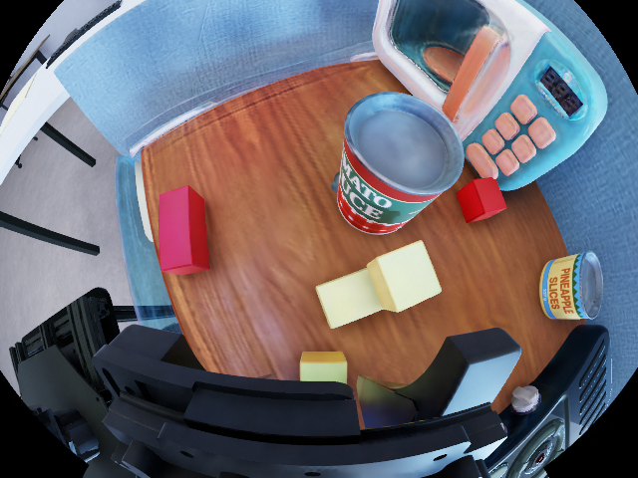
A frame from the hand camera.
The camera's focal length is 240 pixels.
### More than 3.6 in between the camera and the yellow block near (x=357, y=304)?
yep

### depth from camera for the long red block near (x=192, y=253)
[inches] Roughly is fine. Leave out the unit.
6

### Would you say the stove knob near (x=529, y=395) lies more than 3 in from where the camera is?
yep

